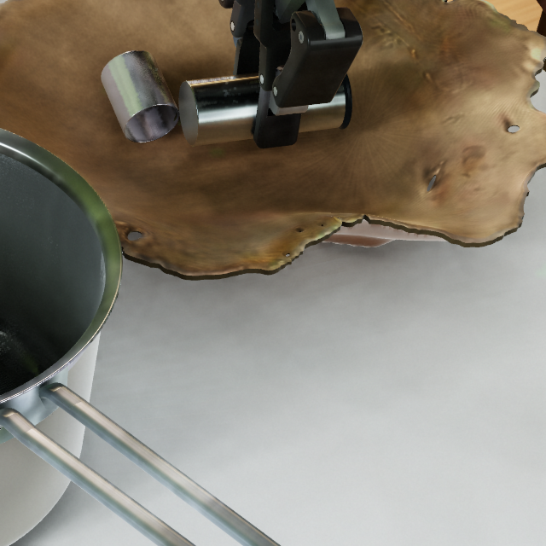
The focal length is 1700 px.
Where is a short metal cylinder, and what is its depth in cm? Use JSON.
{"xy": [142, 108], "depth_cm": 84.5}
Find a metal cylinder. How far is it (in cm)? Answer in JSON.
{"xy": [200, 123], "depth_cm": 83.2}
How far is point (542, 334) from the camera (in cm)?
81.2
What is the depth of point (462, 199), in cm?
82.9
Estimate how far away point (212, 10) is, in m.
0.915
